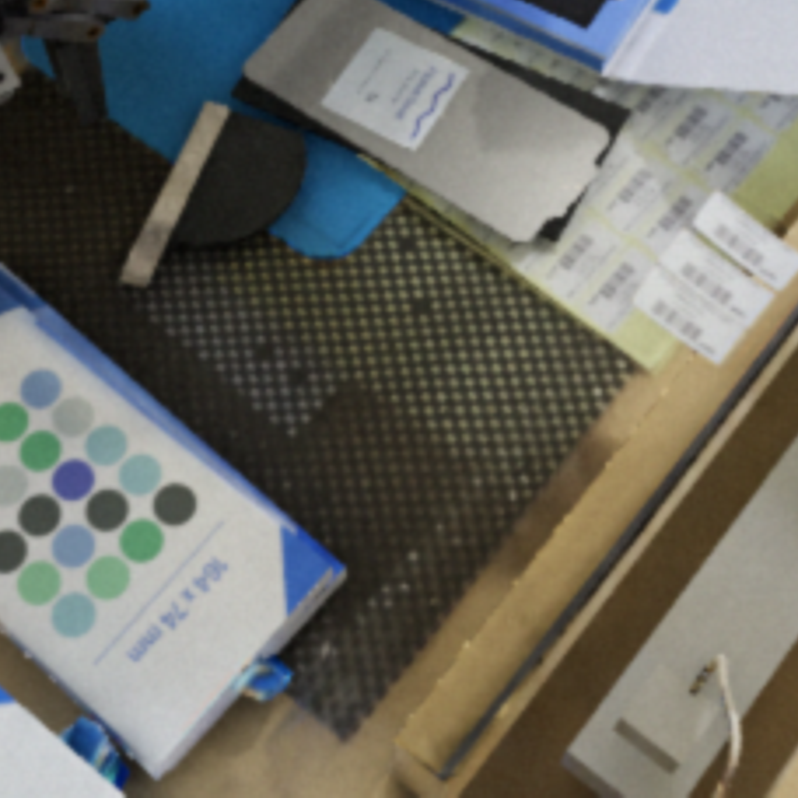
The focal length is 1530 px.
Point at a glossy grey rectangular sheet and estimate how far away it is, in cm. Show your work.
Position in the image: (502, 155)
Edge pixels: (287, 21), (578, 195)
Size in the image = √((578 - 287)² + (195 - 21)²) = 339 px
True size ≈ 16.7 cm
Distance from the camera = focal length × true size / size in the image = 1530 × 16.7 / 339 = 75.4 cm
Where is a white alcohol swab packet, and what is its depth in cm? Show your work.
Position in the image: (411, 78)
Edge pixels: (350, 64), (440, 110)
Size in the image = √((440 - 350)² + (110 - 64)²) = 101 px
True size ≈ 5.0 cm
Distance from the camera = focal length × true size / size in the image = 1530 × 5.0 / 101 = 75.7 cm
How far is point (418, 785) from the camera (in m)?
0.575
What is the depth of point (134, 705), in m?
0.581
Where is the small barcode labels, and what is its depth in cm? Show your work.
Position in the image: (736, 299)
Edge pixels: (669, 245), (759, 312)
Size in the image = √((759 - 669)² + (312 - 245)²) = 112 px
True size ≈ 4.3 cm
Distance from the camera = focal length × true size / size in the image = 1530 × 4.3 / 112 = 58.7 cm
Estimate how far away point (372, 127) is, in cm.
71.7
